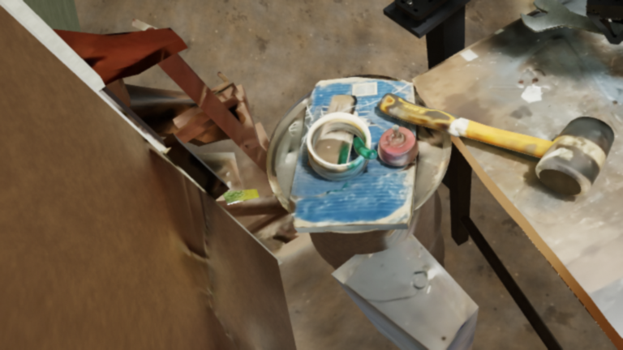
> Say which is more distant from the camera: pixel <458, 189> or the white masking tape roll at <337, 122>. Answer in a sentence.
Out of pixel <458, 189> and the white masking tape roll at <337, 122>, the one further from the camera is pixel <458, 189>.
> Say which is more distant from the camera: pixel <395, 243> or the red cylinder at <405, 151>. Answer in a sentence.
Out of pixel <395, 243> and the red cylinder at <405, 151>, the one further from the camera is pixel <395, 243>.
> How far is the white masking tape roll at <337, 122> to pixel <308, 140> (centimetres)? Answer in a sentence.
The vector from the white masking tape roll at <337, 122> to pixel <308, 140> has a length of 6.2 centimeters.
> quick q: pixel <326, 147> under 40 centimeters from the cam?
Nope
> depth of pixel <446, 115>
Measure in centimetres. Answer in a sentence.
Relative to the camera, pixel <446, 115> sits at a depth of 67.1 centimeters.
